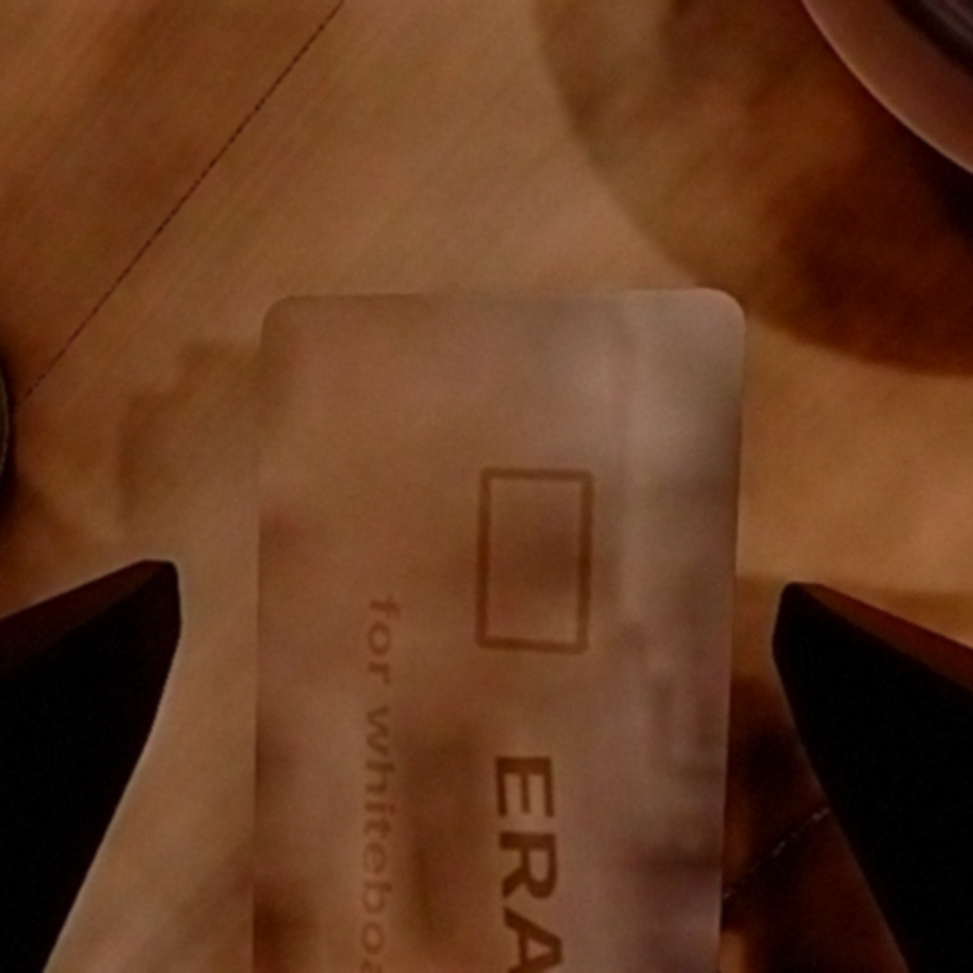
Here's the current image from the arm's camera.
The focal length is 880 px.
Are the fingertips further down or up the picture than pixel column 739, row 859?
Up.
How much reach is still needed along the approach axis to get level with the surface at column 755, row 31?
5.2 centimeters forward.
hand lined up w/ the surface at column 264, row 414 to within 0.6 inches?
no
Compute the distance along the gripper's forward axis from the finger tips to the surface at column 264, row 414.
Approx. 0.7 centimeters.
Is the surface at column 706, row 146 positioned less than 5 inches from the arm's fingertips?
yes
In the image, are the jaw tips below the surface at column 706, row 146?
Yes.
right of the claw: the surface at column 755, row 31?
yes
